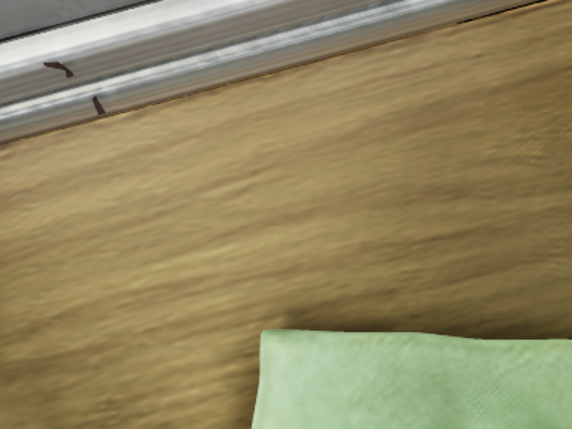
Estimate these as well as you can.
Distance of the point at (119, 228) from the lens?
[A] 24.3 centimetres [B] 16.5 centimetres
A
Depth of the point at (429, 239) from the viewer?
[A] 35.6 centimetres [B] 81.7 centimetres [C] 23.5 centimetres [D] 53.9 centimetres
C
Is the point at (24, 279) in excess of 50 centimetres from the lens?
[A] Yes [B] No
B
Could you estimate how far the point at (137, 404) is from the camera?
[A] 13.2 centimetres [B] 22.9 centimetres [C] 7.6 centimetres
B
Can you measure the point at (182, 335) to the point at (137, 404)?
2.2 centimetres
Please determine how far apart the point at (24, 279) and the point at (119, 228) are.
[A] 2.1 centimetres [B] 4.7 centimetres [C] 3.2 centimetres
C
